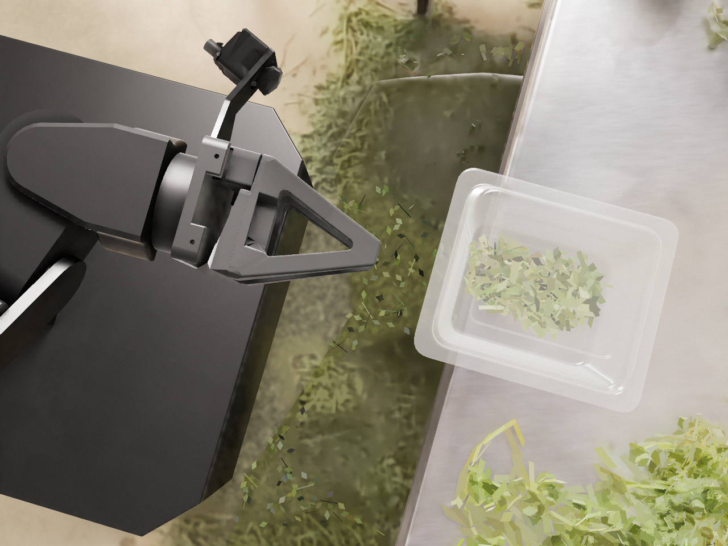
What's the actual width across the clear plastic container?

130 mm

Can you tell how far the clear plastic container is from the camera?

395 mm

